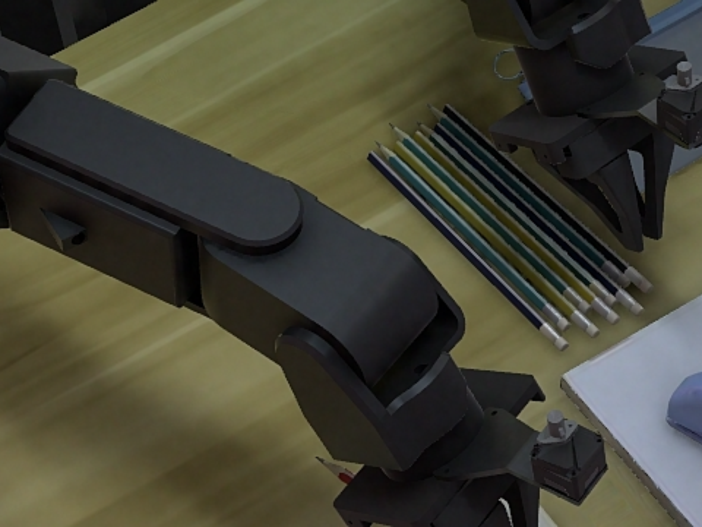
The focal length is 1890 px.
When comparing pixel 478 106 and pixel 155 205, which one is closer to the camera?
pixel 155 205

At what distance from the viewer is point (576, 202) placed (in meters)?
1.17

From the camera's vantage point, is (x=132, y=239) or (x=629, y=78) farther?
(x=629, y=78)

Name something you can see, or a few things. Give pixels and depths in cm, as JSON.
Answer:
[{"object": "dark blue striped pencil", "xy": [497, 281], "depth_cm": 113.3}]

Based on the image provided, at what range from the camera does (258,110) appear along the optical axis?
123.4 cm

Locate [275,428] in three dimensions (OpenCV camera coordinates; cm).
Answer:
(-4.3, 9.5, 108.3)

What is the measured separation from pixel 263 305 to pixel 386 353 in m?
0.06

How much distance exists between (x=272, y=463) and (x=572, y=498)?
0.26 m

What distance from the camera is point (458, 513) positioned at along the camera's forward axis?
2.913 feet

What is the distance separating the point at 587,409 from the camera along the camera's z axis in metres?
1.07

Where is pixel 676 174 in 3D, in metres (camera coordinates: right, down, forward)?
(0.203, -0.055, 1.182)

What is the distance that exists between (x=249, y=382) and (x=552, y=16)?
10.82 inches

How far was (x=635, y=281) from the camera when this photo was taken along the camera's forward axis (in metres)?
1.13

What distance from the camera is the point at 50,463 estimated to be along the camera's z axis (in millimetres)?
1073

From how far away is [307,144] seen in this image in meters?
1.21

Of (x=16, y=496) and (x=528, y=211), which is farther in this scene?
(x=528, y=211)

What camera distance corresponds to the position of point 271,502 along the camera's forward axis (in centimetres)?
105.3

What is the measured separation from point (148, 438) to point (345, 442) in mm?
221
